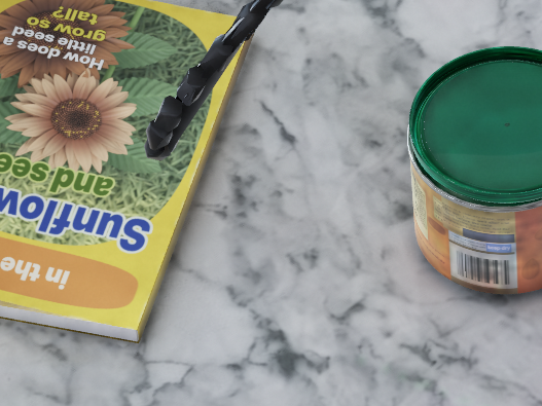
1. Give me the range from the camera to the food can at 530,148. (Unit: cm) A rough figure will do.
181
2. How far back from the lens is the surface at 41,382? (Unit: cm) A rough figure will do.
183
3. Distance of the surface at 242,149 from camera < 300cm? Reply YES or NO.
YES
